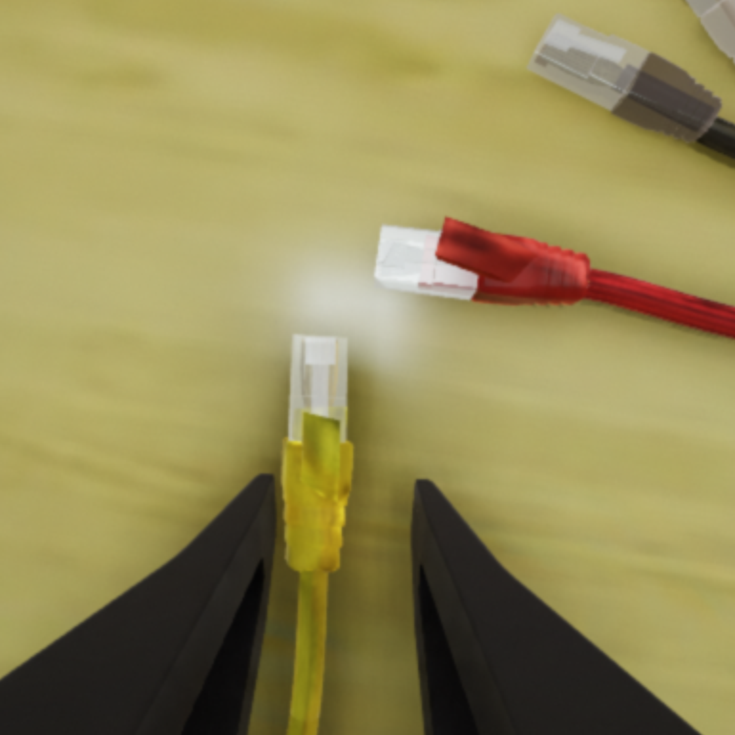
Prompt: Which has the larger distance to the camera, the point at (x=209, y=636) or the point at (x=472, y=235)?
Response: the point at (x=472, y=235)

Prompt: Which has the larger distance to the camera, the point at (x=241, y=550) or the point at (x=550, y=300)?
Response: the point at (x=550, y=300)

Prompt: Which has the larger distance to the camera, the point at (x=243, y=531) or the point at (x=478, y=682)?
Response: the point at (x=243, y=531)

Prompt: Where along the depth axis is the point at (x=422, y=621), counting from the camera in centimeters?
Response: 10.1 centimetres

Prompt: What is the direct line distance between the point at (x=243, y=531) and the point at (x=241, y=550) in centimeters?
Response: 0.3 centimetres

